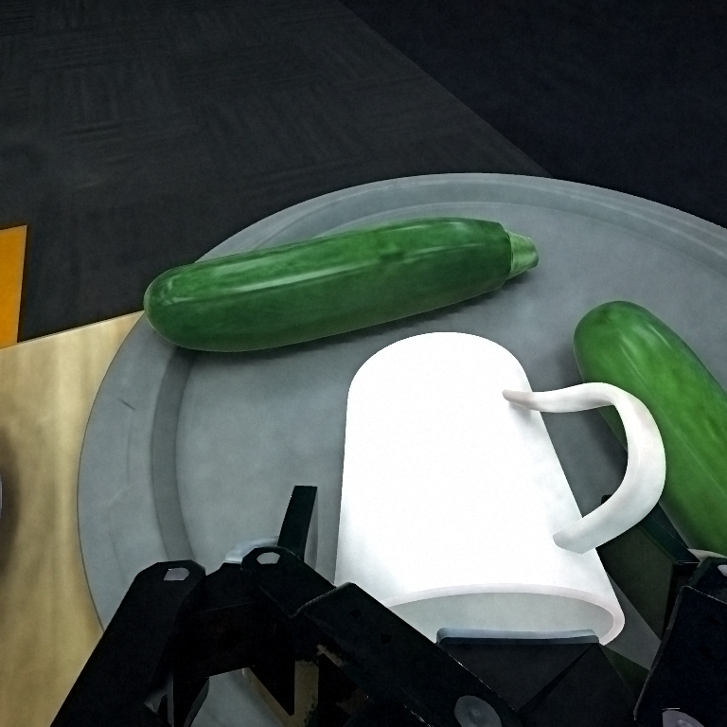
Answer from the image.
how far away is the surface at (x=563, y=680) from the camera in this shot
8.2 cm
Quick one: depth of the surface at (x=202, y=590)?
10.1 cm
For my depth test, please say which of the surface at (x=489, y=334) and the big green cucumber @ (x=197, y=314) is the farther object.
the surface at (x=489, y=334)
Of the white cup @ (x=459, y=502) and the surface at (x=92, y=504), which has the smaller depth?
the white cup @ (x=459, y=502)
